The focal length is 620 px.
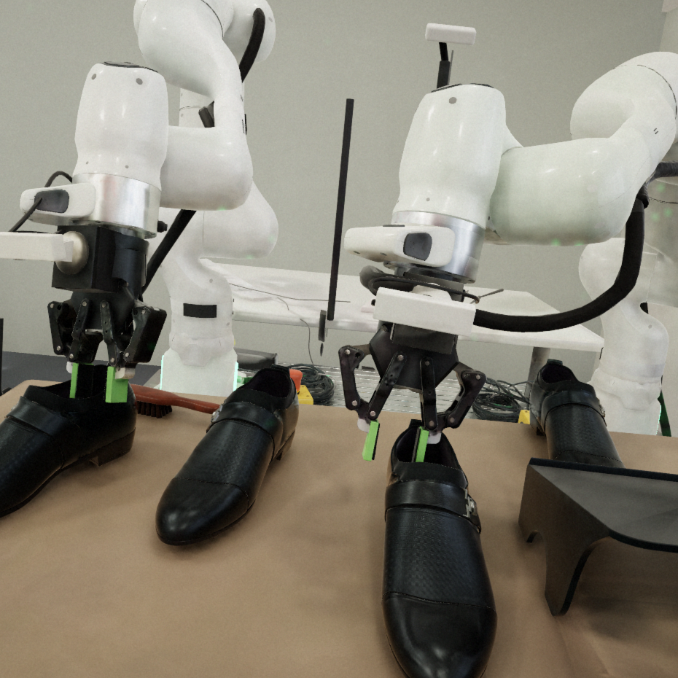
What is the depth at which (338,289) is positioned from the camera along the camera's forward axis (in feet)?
6.339

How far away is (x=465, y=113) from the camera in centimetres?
53.1

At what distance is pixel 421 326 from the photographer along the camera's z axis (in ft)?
1.536

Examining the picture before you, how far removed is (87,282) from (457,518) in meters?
0.409

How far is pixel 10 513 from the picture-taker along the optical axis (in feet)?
1.930

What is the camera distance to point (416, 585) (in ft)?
1.529

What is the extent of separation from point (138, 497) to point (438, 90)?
492mm

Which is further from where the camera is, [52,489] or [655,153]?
[52,489]

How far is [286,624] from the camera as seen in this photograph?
1.569 ft

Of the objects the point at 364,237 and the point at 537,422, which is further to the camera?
the point at 537,422

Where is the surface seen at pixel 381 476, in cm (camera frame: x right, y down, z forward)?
(5.0, 16.2, 72.5)

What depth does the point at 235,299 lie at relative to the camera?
5.414ft

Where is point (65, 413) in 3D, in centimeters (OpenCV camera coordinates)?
(-27.3, 7.5, 62.3)

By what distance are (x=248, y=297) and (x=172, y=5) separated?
0.908m

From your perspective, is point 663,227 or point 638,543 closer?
point 638,543

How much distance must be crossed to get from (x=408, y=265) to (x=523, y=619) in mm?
311

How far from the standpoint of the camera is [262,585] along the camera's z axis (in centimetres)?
51.9
